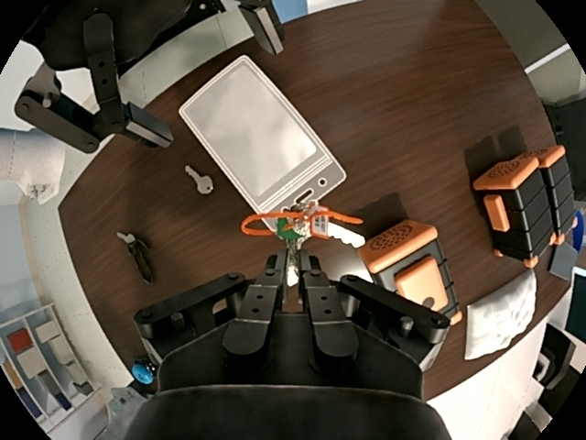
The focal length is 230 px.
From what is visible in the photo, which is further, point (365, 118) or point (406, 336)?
point (365, 118)

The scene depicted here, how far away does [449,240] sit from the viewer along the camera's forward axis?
10.40 inches

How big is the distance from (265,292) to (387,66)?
1.091ft

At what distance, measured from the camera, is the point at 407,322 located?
7.1cm

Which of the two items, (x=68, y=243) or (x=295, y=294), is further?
(x=68, y=243)

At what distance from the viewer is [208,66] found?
11.03 inches

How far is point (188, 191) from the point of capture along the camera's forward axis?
0.301 meters

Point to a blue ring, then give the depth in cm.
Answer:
(140, 371), 32.0 cm

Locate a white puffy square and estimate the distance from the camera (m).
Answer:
(489, 315), 0.237 m

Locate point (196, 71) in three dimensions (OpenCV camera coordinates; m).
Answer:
(-0.154, -0.236, 0.283)

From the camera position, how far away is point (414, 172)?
0.862ft

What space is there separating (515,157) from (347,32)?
0.342 meters

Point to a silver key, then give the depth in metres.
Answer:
(203, 188), 0.294 metres

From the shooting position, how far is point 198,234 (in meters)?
0.305

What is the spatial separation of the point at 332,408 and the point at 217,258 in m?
0.306

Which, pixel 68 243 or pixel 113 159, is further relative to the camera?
pixel 68 243

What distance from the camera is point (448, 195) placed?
25.9 cm

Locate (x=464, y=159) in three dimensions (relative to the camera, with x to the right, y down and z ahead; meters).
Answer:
(0.247, -0.088, 0.250)

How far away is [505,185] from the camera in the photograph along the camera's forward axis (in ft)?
0.588

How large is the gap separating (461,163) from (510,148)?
12.6cm
